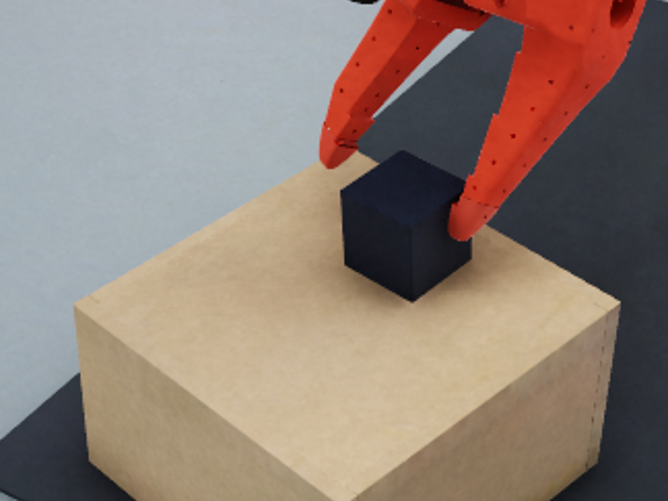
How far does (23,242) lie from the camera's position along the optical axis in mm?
669

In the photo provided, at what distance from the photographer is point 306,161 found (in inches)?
27.64

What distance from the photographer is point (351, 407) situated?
483 millimetres

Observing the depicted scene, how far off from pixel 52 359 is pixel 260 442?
0.162 m

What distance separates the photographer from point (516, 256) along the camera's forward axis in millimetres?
533

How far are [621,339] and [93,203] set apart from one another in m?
0.225

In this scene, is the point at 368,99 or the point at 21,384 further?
the point at 21,384

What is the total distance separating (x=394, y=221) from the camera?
0.503 metres

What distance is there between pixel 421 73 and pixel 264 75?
2.77 inches

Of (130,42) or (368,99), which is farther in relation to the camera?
(130,42)

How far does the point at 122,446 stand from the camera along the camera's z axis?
541 mm

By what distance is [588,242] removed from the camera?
64.6 centimetres

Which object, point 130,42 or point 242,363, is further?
point 130,42

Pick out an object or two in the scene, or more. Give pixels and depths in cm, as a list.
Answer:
- wooden box [275, 456]: 46.9 cm
- dark cube [405, 186]: 51.5 cm

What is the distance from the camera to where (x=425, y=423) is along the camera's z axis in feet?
1.564

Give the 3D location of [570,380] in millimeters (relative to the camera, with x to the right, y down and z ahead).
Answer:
(72, 40, 513)

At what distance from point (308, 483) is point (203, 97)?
0.316m

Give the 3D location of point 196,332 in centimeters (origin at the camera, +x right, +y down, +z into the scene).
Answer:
(-4.2, 2.5, 51.2)
